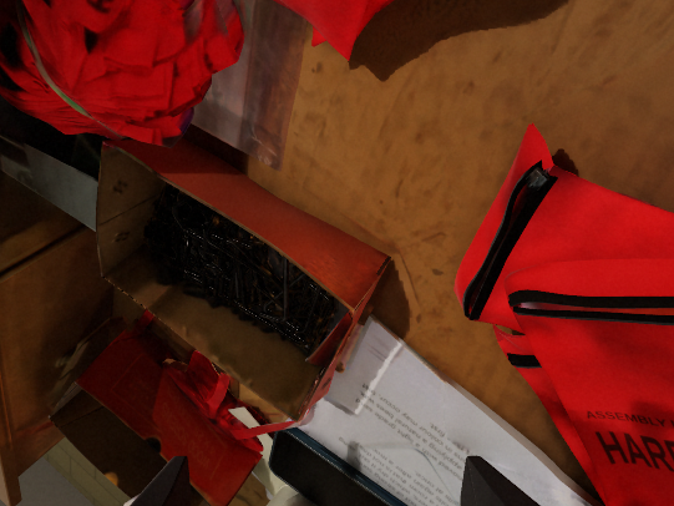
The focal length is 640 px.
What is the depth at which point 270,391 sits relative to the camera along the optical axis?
0.467 metres

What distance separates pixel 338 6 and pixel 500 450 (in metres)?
0.311

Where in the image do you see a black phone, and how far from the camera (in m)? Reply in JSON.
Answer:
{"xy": [333, 497], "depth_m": 0.581}

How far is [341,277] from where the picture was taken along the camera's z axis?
1.250 feet

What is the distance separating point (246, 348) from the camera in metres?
0.491

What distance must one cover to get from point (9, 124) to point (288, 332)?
0.281m

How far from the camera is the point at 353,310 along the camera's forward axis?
36.7 centimetres

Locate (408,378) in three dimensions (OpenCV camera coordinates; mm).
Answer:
(50, 89, 464)

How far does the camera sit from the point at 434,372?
0.447m

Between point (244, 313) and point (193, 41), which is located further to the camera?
point (244, 313)

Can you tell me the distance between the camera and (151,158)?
408 mm

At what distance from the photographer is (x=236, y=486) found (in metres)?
0.596

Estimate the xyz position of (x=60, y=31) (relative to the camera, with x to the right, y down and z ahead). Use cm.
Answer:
(-15.0, -12.0, 33.8)

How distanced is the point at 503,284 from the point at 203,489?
0.373 meters

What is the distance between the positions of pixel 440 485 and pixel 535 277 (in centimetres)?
25.4

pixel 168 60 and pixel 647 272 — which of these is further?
pixel 168 60

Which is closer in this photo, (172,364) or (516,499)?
(516,499)

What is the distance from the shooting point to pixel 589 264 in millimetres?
293
